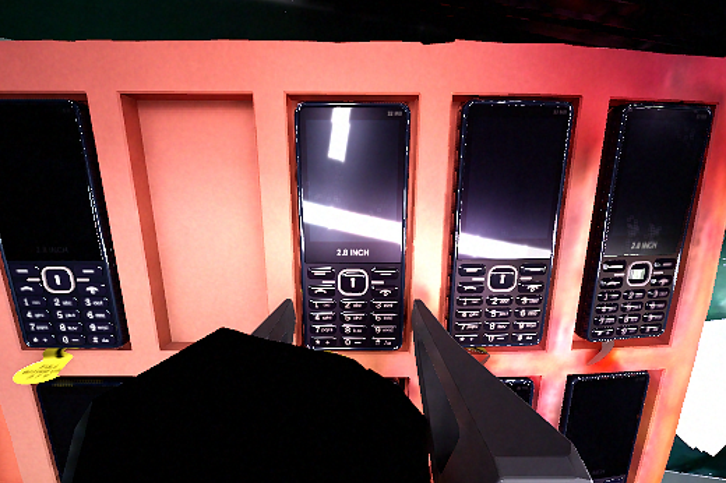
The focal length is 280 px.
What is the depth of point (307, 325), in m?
0.150
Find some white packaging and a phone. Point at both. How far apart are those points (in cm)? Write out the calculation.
White packaging: at (714, 420), depth ≈ 30.2 cm
Phone: at (366, 151), depth ≈ 13.2 cm
Difference across the image ≈ 44.5 cm
Depth difference = 30.2 - 13.2 = 17.0 cm
Distance = sqrt(difference across the image^2 + depth difference^2) = sqrt(44.5^2 + 17.0^2) = 47.6 cm
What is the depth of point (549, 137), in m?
0.134
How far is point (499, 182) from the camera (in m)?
0.137
